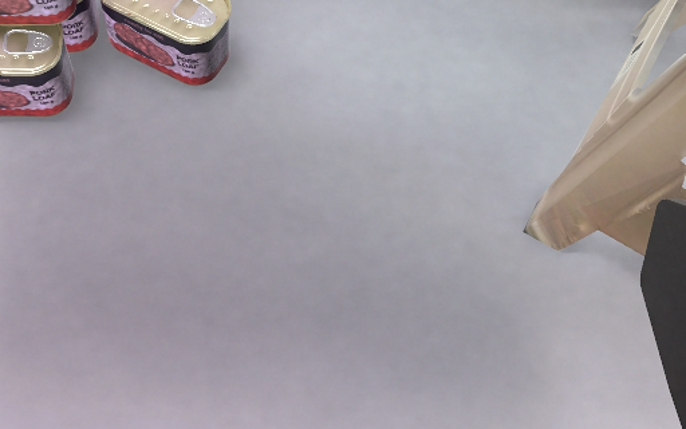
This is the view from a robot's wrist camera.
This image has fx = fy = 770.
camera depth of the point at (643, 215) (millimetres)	530
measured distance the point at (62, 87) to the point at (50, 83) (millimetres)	15
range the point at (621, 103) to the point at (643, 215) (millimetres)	78
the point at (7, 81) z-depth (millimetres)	538
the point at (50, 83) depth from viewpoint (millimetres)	551
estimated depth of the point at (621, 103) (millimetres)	531
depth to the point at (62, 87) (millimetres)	566
